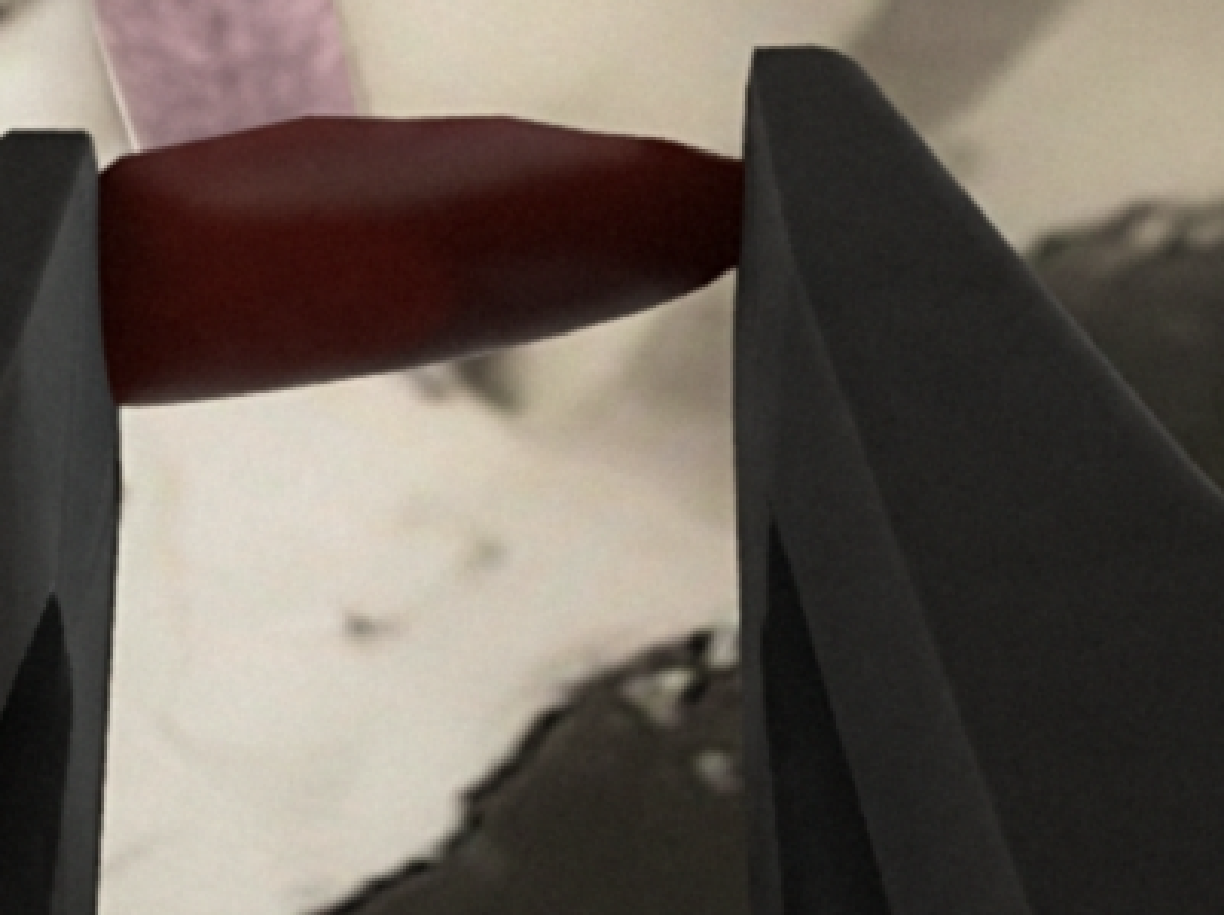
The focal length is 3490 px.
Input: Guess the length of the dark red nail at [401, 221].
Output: around 21 mm
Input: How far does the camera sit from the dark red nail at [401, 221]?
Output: around 108 mm
